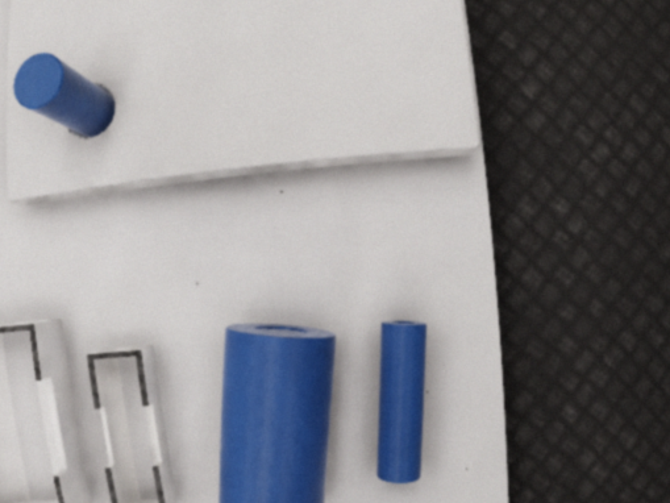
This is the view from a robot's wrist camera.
is the thin blue rod near (396, 400) further away than 10 cm from cam
(A) Yes (B) No
A
Checking: how far is point (442, 472) from my camera right now?
(A) 19 cm (B) 9 cm (C) 40 cm (D) 4 cm
A
From this vantage point, how far off is point (277, 292)?
(A) 13 cm (B) 19 cm
B
How far from the camera would you say the large blue cylinder near (281, 381) is?
(A) 16 cm (B) 25 cm
A
